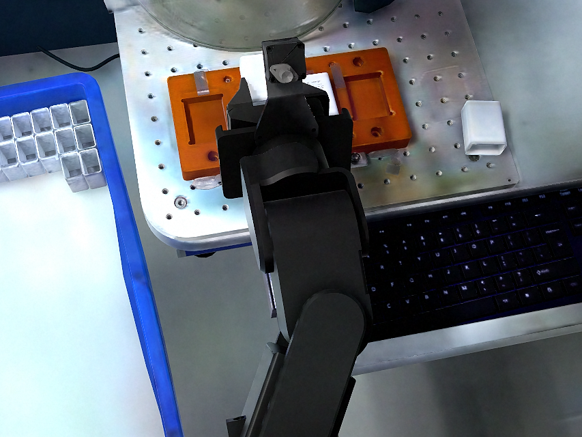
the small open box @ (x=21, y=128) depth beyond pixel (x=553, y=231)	23.8 centimeters
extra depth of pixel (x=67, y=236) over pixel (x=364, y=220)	43.9 centimeters
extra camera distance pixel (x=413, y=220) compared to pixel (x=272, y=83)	22.0 centimeters
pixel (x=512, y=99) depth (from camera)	72.9 centimeters
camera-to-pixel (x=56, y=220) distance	94.0 centimeters
